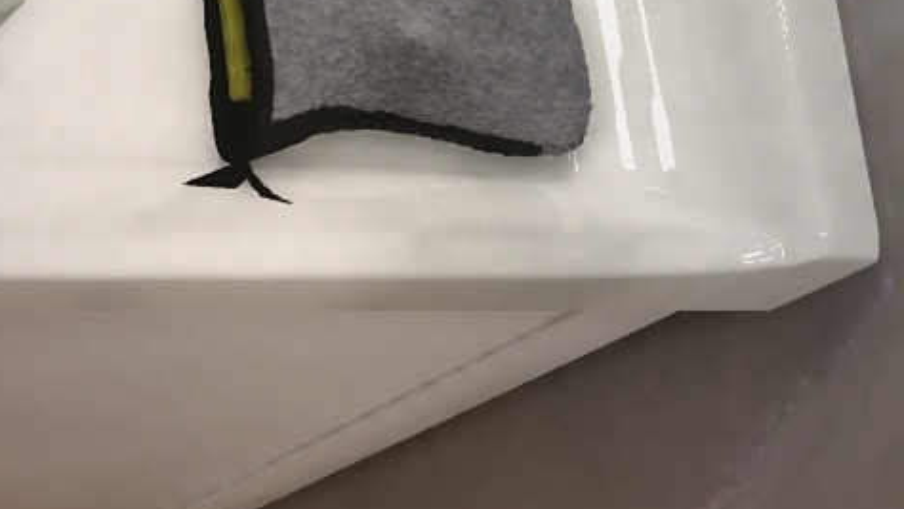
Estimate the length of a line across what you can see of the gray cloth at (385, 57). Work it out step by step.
Real size ≈ 14.8 cm
Endpoints: (210, 62), (585, 52)
Size in pixels = √((585 - 210)² + (62 - 52)²) = 375 px
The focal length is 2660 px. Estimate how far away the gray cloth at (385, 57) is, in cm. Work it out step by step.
Distance from the camera = focal length · real size / size in pixels = 2660 · 14.8 / 375 = 105.0 cm
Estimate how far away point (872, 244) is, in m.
1.01
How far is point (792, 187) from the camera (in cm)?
100.8
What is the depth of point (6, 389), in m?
1.11
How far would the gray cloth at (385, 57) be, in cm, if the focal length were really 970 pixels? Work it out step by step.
Distance from the camera = focal length · real size / size in pixels = 970 · 14.8 / 375 = 38.3 cm
